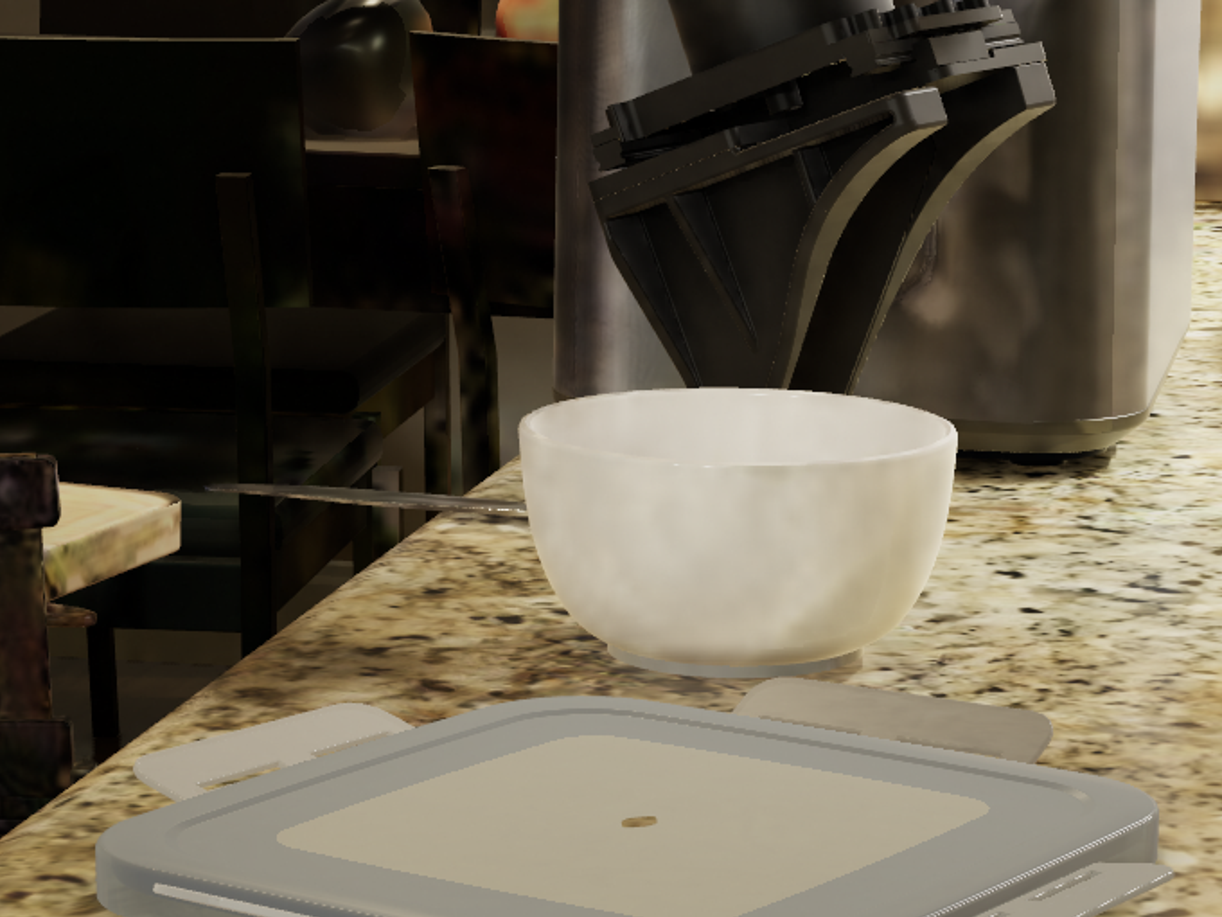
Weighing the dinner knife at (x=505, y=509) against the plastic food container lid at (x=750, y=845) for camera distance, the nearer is the plastic food container lid.
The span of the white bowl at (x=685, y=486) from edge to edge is 10.0 centimetres.
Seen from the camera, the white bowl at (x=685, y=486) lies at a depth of 104.1 centimetres.
